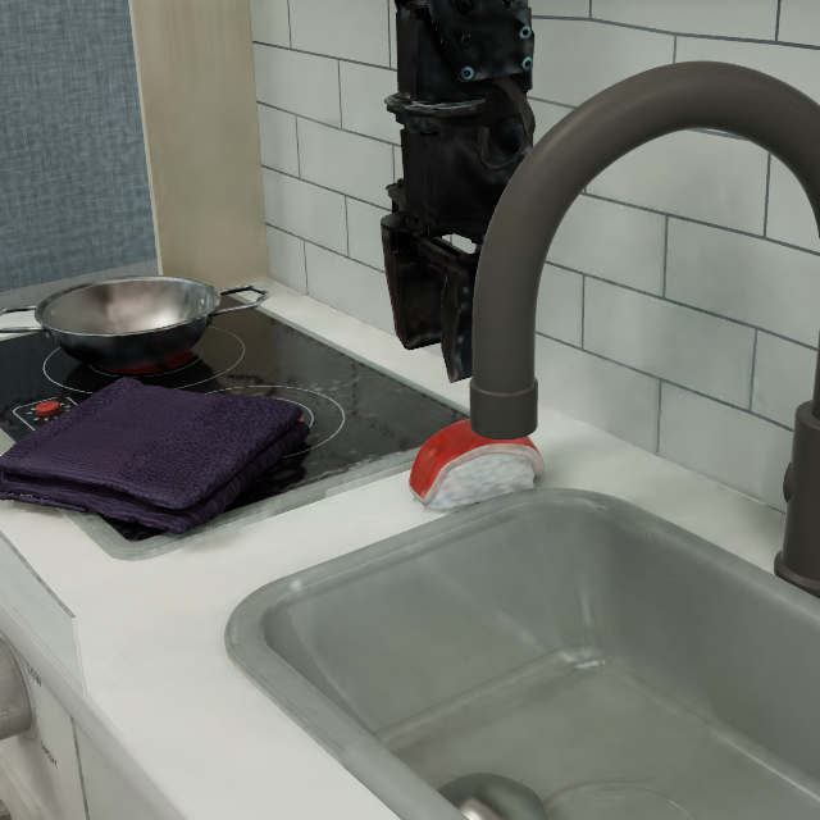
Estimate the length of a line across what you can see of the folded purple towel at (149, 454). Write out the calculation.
Real size: about 10.6 cm
Endpoints: (23, 437), (263, 471)
Size in the image = sqrt((263 - 23)^2 + (471 - 437)^2) = 242 px
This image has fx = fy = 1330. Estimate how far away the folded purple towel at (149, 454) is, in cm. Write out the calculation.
Depth = focal length * real size / size in the image = 1330 * 10.6 / 242 = 58.3 cm
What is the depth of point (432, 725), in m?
0.52
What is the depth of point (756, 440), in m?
0.55
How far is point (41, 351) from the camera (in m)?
0.73
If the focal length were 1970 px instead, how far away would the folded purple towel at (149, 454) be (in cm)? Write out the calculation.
Depth = focal length * real size / size in the image = 1970 * 10.6 / 242 = 86.3 cm
